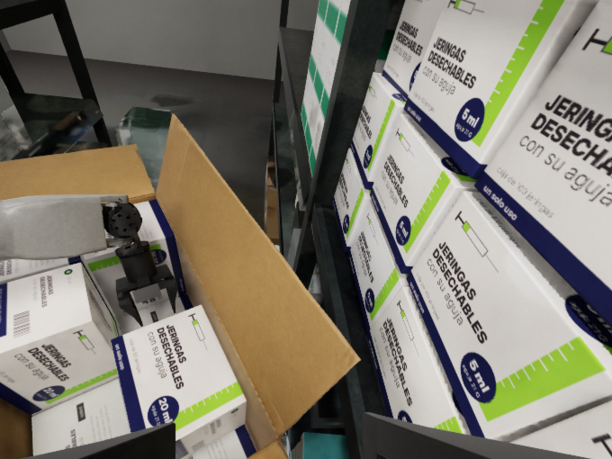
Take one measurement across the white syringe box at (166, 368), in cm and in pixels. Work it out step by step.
Physical size ~ 25.5 cm
Endpoints: (146, 325), (203, 448)
Size in the image = sqrt((203 - 146)**2 + (448 - 325)**2) = 136 px
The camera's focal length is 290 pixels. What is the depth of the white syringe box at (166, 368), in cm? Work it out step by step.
Depth = focal length * physical size / size in the image = 290 * 25.5 / 136 = 54.4 cm
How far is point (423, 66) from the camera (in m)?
0.38
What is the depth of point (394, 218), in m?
0.43
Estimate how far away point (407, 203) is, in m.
0.40
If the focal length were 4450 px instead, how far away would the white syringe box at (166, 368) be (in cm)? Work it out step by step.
Depth = focal length * physical size / size in the image = 4450 * 25.5 / 136 = 834.4 cm
